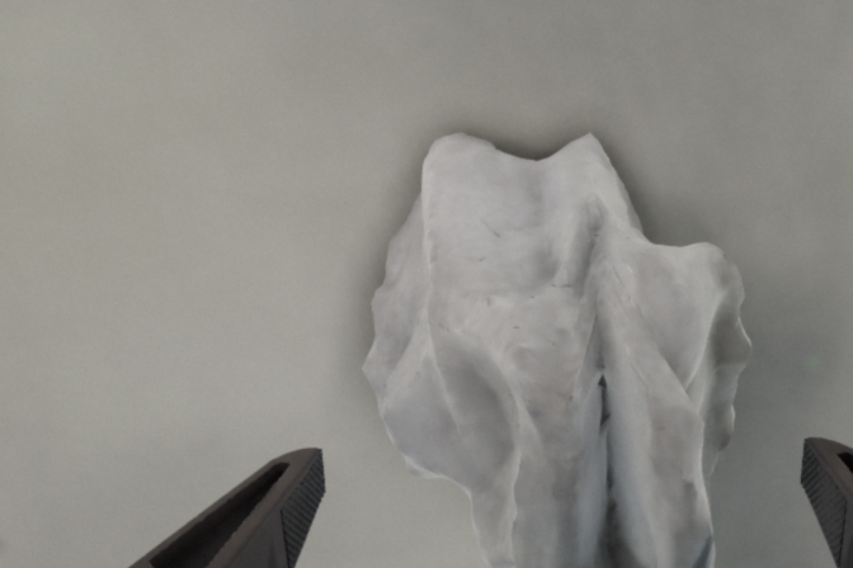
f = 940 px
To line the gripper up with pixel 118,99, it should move 10.5 cm to the left and 5.9 cm up.
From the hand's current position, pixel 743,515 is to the right.
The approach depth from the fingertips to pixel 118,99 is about 6.8 cm.
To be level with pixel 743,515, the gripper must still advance 10.2 cm.
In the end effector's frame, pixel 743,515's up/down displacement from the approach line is 7.7 cm down.
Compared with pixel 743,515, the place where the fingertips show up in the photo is higher.
